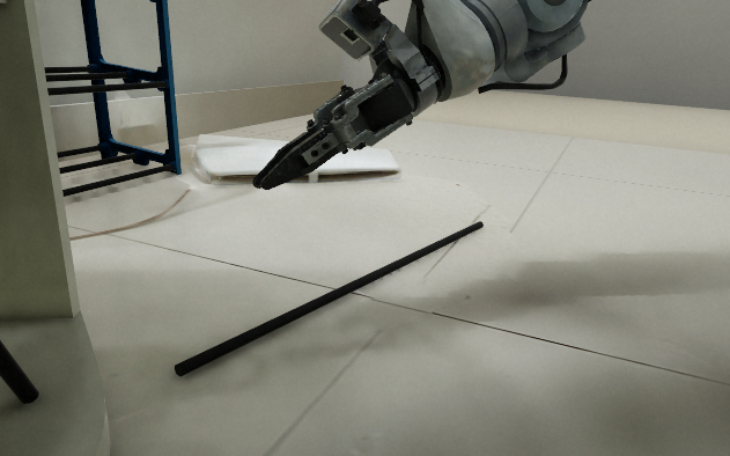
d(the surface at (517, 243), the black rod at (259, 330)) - 41 cm
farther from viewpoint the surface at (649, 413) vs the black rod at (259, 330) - the black rod at (259, 330)
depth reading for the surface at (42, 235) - 42 cm
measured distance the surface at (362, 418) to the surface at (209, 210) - 54 cm
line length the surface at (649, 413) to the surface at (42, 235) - 49 cm
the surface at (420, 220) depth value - 84 cm
